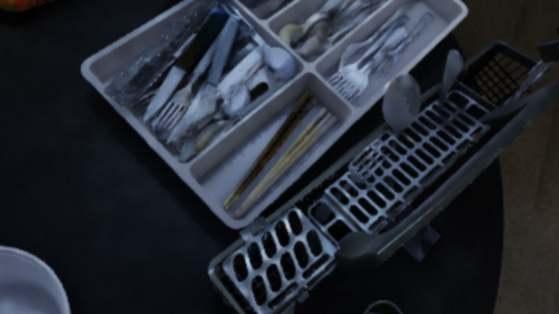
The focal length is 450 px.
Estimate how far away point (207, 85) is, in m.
0.592
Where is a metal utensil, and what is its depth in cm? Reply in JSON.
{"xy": [453, 67], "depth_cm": 44.6}
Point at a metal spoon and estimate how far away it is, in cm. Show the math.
Pixel: (396, 99)
Endpoints: (386, 119), (417, 85)
Size in the image = sqrt((417 - 386)^2 + (119 - 85)^2) = 46 px
Actual size: about 5.0 cm
Distance from the camera = focal length * actual size / size in the image = 450 * 5.0 / 46 = 48.9 cm
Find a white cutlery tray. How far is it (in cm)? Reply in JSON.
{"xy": [255, 133], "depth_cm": 60.1}
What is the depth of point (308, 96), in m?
0.633
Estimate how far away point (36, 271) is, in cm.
44.7
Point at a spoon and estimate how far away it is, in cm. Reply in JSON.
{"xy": [324, 23], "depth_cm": 67.3}
